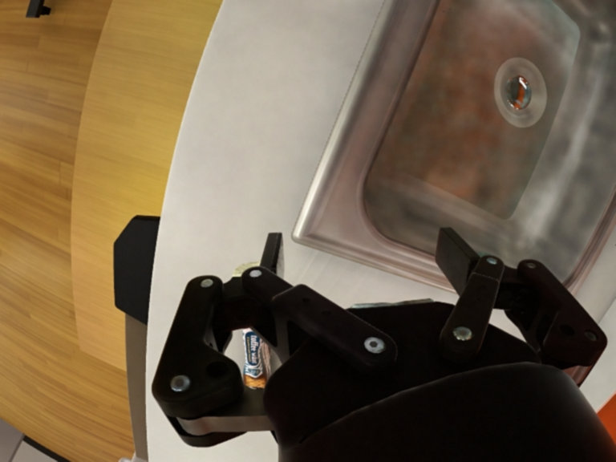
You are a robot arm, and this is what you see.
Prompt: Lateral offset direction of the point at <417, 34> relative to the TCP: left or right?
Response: Right

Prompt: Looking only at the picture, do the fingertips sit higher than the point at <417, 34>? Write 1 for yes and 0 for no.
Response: 0

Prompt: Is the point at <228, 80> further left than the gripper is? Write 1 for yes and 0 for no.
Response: 1

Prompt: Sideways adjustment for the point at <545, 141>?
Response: 297 millimetres right

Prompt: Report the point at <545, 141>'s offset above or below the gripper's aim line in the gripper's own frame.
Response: 51 millimetres up

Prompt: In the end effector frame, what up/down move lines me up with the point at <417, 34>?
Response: 129 millimetres up

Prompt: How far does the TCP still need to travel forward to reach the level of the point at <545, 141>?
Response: 185 millimetres

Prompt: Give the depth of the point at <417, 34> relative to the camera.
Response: 190 millimetres

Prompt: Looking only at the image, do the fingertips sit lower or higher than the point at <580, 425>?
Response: Higher

